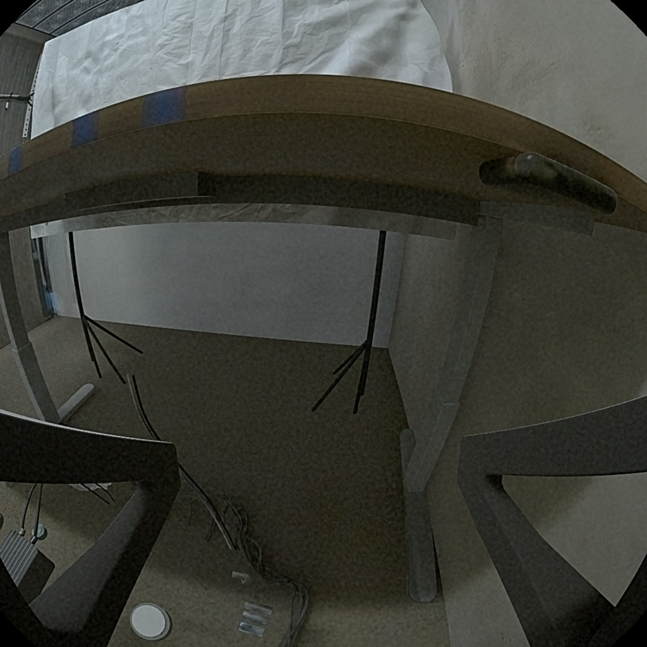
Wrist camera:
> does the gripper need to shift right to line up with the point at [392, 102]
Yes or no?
Yes.
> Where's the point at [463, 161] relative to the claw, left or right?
Right.
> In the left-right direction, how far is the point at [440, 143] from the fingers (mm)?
75 mm to the right.
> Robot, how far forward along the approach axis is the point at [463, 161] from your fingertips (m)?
0.111 m.
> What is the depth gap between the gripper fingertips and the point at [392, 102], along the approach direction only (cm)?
4.4 cm.
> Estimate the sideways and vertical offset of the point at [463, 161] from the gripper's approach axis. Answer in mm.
110 mm to the right and 168 mm up.
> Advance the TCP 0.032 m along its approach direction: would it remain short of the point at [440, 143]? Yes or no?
Yes.
